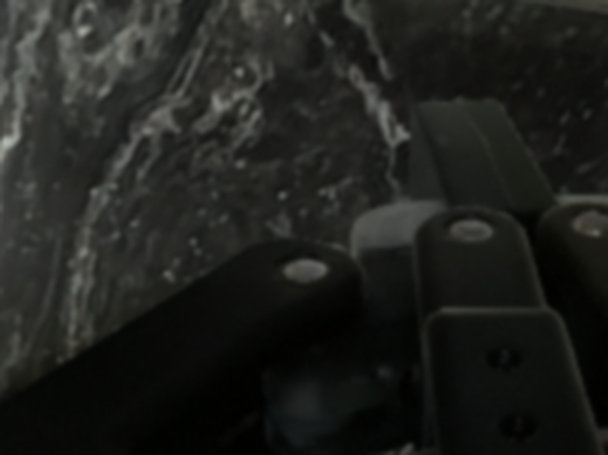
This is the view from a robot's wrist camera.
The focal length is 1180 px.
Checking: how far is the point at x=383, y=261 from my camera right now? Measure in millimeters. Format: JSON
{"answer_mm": 131}
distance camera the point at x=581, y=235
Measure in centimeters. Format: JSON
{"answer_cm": 12.2}
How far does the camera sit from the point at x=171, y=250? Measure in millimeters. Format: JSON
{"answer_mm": 237}
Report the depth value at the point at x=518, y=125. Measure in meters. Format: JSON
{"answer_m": 0.240}
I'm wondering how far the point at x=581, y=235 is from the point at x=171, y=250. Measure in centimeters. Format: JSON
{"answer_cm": 12.8}
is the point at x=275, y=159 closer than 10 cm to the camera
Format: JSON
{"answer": false}
